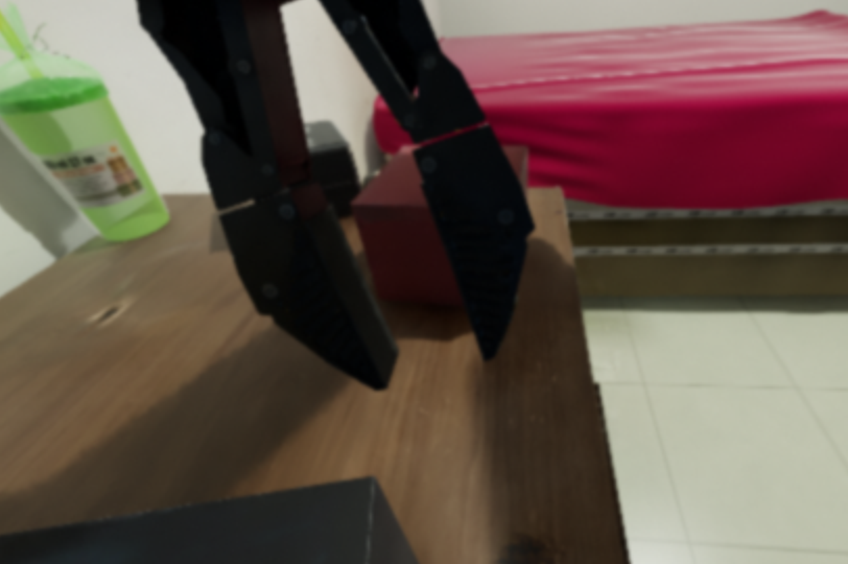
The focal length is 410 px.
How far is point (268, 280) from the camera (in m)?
0.132
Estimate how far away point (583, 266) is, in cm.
133.9
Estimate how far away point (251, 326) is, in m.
0.313
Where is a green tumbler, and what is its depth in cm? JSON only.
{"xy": [99, 170], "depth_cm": 38.5}
